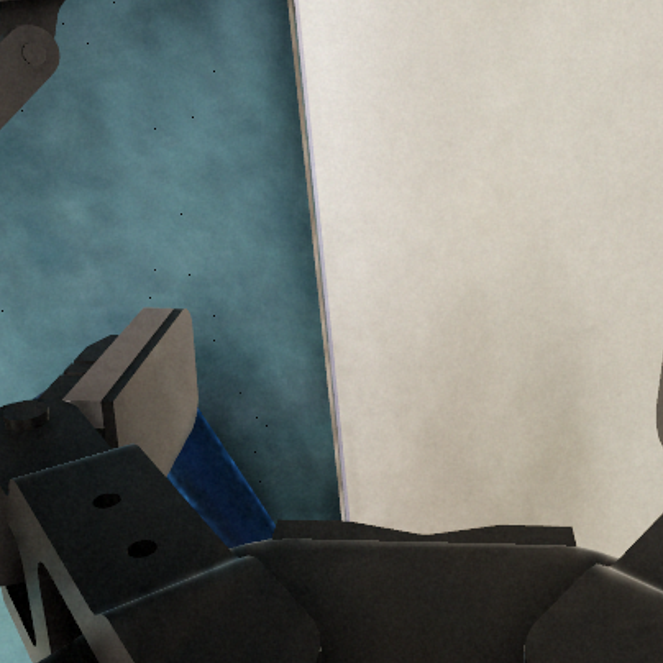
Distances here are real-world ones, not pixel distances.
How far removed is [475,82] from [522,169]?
0.023 m

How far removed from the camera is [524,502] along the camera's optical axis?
22.6 cm

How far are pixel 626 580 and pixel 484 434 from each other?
0.486ft

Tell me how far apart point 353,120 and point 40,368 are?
190 millimetres

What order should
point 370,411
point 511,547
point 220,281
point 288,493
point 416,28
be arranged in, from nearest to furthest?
point 511,547 < point 416,28 < point 370,411 < point 220,281 < point 288,493

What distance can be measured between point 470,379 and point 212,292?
0.409ft

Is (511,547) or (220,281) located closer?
(511,547)

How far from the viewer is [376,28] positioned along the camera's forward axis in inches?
6.88

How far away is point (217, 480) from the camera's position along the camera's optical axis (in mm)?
317

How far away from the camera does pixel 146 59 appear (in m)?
0.279

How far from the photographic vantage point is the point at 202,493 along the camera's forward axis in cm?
30.7

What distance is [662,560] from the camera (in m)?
0.073

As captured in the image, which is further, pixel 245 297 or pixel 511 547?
pixel 245 297

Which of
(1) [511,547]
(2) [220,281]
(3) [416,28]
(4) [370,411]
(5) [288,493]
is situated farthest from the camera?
(5) [288,493]

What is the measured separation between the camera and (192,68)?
27.8 cm

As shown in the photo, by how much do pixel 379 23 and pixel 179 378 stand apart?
82mm

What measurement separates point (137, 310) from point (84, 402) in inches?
7.82

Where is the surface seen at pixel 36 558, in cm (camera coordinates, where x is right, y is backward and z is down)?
(-2.8, -8.8, 2.2)

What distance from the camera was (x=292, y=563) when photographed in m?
0.085

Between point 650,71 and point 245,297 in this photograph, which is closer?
point 650,71

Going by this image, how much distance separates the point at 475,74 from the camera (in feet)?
0.601

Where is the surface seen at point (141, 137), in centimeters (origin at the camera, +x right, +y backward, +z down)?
(-6.0, -28.9, -6.3)

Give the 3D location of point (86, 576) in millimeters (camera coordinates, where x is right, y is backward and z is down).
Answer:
(-20, -75, 20)
